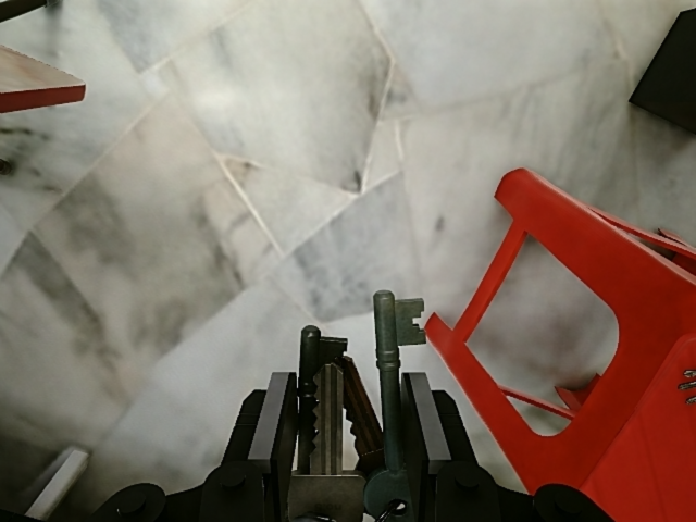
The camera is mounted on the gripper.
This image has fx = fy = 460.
<question>How much distance separates the camera from the red plastic stool at <634, 433>? Reply in plain English.</question>
<answer>I'd say 0.417m.</answer>
<question>What's the depth to the keys at <350, 495>? Reply in plain English.</question>
<answer>I'd say 0.141m.</answer>
<question>which one is more distant the spot at <82, 473> or the spot at <72, 183>
Reply in plain English.</question>
<answer>The spot at <82, 473> is the farther one.</answer>
<question>Between the keys at <350, 495> and the red plastic stool at <634, 433>, how far is it? Reply in plain English.</question>
<answer>Estimated: 0.389m.</answer>
<question>I'd like the distance from the camera to the spot at <200, 250>. Reply in plain English.</question>
<answer>Looks like 0.821m.</answer>
<question>Hey, which is nearer the camera, the spot at <132, 360> or the spot at <139, 78>? Reply in plain English.</question>
<answer>Should be the spot at <139, 78>.</answer>
